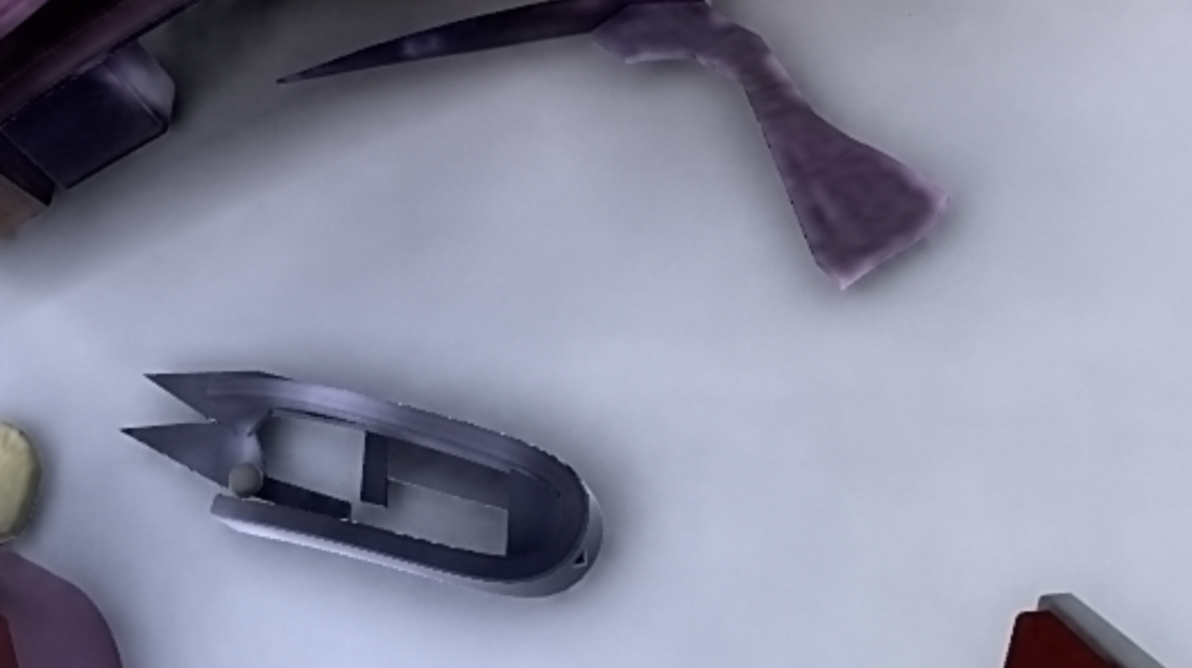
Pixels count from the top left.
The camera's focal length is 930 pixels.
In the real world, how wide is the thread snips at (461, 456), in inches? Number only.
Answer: 1.1
